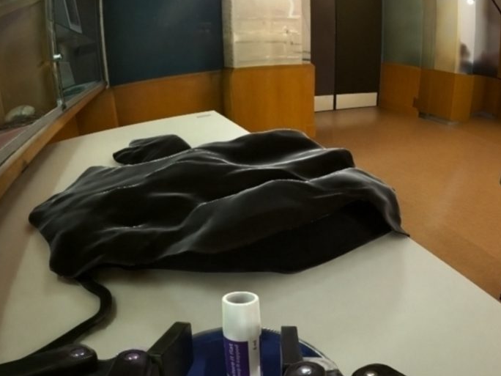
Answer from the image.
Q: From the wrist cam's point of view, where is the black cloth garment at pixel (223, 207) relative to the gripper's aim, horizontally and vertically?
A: 36 mm to the left; 67 mm up
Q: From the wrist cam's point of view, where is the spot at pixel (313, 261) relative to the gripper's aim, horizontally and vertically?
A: 60 mm to the right; 8 mm up
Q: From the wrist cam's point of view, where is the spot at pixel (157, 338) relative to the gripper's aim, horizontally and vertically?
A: 84 mm to the left; 51 mm down
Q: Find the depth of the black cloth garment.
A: 298 mm
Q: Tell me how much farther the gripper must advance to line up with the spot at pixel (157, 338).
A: 101 mm
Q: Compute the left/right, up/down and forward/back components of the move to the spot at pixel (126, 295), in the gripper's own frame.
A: 134 mm to the left; 27 mm down; 140 mm forward
